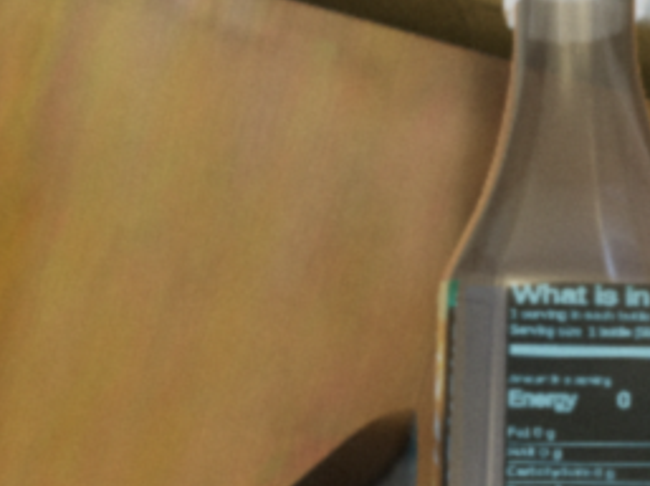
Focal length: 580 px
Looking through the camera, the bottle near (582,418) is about 10.4 cm away.
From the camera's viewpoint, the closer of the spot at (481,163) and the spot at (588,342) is the spot at (588,342).
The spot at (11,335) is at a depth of 19.9 cm.
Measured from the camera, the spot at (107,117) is 19.9 cm away.
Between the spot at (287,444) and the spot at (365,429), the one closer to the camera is the spot at (365,429).
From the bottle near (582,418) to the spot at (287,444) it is 10.1 cm.
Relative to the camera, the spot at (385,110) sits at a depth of 18.4 cm.
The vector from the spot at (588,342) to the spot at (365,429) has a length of 5.1 cm.
